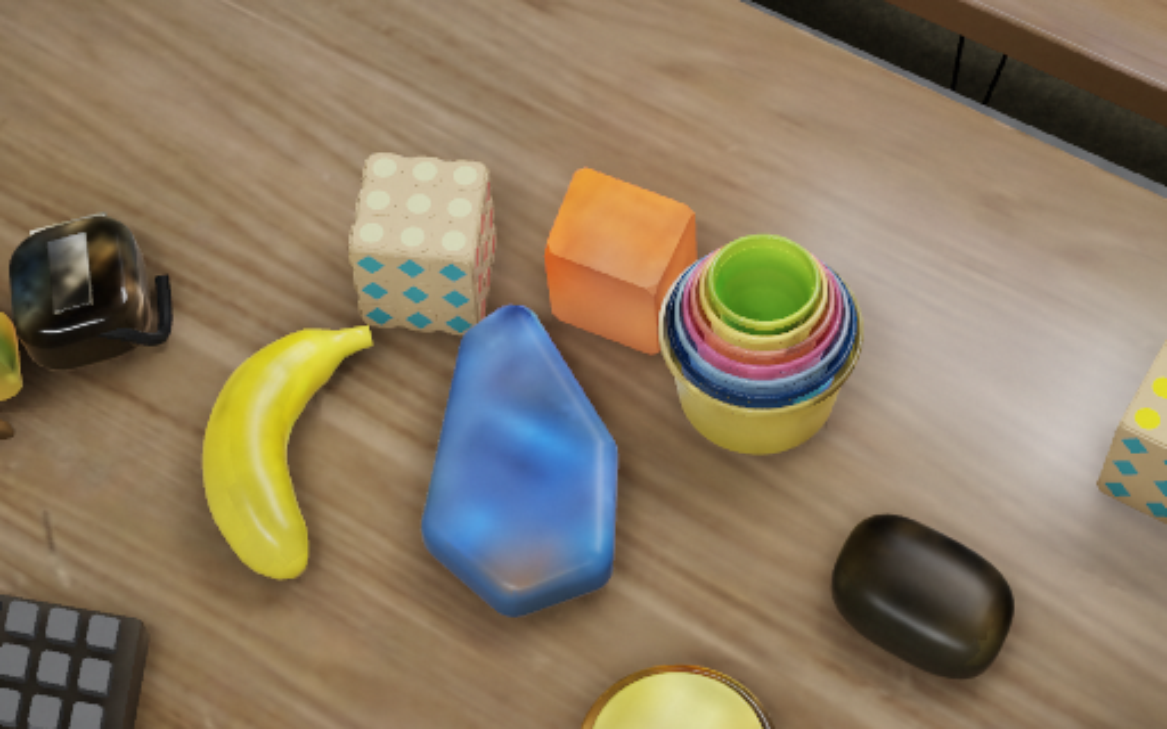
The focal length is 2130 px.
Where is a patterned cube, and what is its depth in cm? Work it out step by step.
Position in the image: (420, 238)
Endpoints: (414, 330), (430, 157)
Apparent size = √((430 − 414)² + (330 − 157)²) = 174 px
Physical size ≈ 8.0 cm
Depth = focal length × physical size / apparent size = 2130 × 8.0 / 174 = 97.9 cm
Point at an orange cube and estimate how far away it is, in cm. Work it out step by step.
Position in the image: (598, 247)
Endpoints: (589, 332), (646, 189)
Apparent size = √((646 − 589)² + (332 − 189)²) = 154 px
Physical size ≈ 7.2 cm
Depth = focal length × physical size / apparent size = 2130 × 7.2 / 154 = 99.6 cm
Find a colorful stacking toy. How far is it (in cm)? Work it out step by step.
Position in the image: (755, 338)
Endpoints: (677, 387), (854, 298)
Apparent size = √((854 − 677)² + (387 − 298)²) = 198 px
Physical size ≈ 8.7 cm
Depth = focal length × physical size / apparent size = 2130 × 8.7 / 198 = 93.6 cm
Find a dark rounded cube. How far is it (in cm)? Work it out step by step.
Position in the image: (101, 297)
Endpoints: (71, 221), (106, 362)
Apparent size = √((106 − 71)² + (362 − 221)²) = 145 px
Physical size ≈ 6.7 cm
Depth = focal length × physical size / apparent size = 2130 × 6.7 / 145 = 98.4 cm
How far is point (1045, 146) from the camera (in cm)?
103.5
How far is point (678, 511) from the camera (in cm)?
93.2
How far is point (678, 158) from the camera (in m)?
1.04
